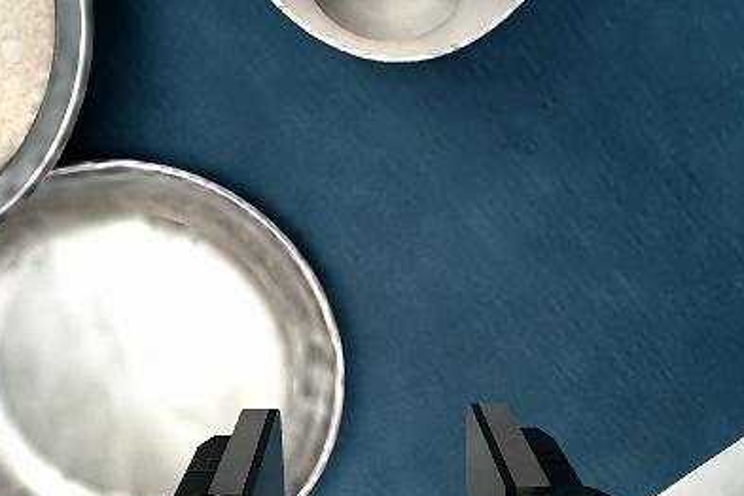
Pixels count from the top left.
Estimate the left/right move needed to align the gripper with pixel [669, 250]. A rough figure will do.
That's 4 in right.

How far forward must the end effector still travel before its fingertips draw even with pixel [669, 250]? A rough figure will do.
It's 5 in.

In this wrist-cam shot, is pixel [574, 44] right of the fingers?
yes

Moving forward 2 in along where it's aimed, does the hand stay short of pixel [574, 44]?
yes

In the image, to point at pixel [574, 44], up or down for the end effector?
Head up to aim at pixel [574, 44].

